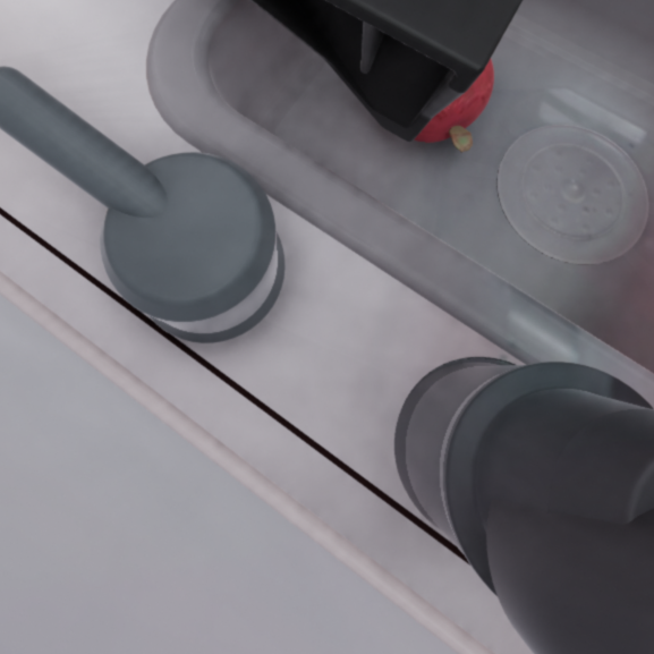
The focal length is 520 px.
- pixel column 223, row 91 to pixel column 374, row 16 depth separation (centimetres): 8.3
- depth to the tap knob @ column 204, row 230 (centimetres): 9.9
- camera-to-pixel column 611, row 274 distance (centimetres): 21.8
- pixel column 23, row 196 vs pixel column 535, row 145 closest: pixel column 23, row 196
